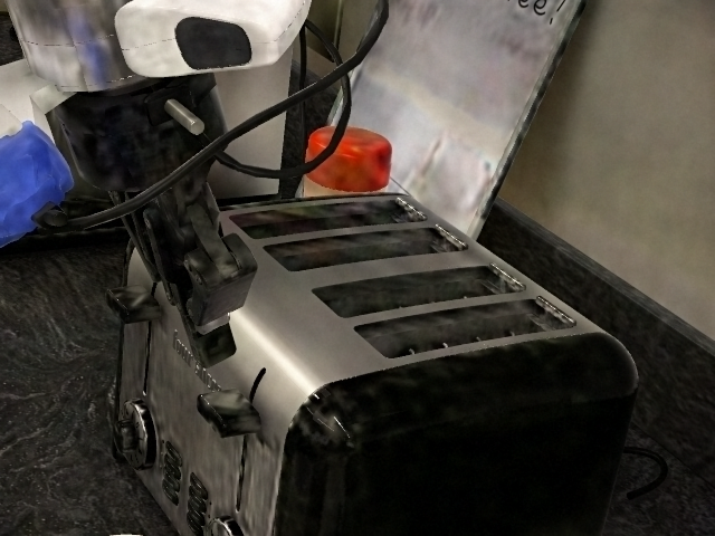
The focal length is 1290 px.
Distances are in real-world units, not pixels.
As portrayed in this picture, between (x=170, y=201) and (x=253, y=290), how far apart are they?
7.26 inches

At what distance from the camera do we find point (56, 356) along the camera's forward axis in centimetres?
104.2

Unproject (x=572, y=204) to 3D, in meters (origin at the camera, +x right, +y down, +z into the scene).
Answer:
(0.189, -0.056, 1.131)

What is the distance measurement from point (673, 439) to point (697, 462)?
0.03 metres

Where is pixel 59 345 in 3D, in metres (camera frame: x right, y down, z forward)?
(-0.245, 0.064, 1.059)

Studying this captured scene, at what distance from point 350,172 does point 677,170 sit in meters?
0.26

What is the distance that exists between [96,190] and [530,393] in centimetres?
62.3

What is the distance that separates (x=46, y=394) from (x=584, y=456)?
43.3 cm

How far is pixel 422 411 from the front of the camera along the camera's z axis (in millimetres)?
696

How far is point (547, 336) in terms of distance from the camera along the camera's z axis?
0.77m

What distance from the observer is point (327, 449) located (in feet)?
2.21

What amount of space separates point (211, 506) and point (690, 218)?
17.89 inches

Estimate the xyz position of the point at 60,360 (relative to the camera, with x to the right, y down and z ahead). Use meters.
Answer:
(-0.239, 0.074, 1.038)

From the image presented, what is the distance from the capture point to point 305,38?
1475 mm

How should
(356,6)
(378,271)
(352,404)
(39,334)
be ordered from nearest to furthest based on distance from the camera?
(352,404)
(378,271)
(39,334)
(356,6)

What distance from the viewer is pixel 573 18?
106.7 centimetres

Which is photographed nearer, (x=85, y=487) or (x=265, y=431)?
(x=265, y=431)

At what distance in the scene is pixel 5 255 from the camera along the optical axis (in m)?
1.19

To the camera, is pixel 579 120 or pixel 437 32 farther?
pixel 437 32

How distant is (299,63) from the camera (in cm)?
154.8

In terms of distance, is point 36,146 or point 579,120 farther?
point 579,120

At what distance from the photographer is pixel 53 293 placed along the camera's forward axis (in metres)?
1.14

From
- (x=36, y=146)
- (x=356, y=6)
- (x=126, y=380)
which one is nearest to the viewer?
(x=36, y=146)
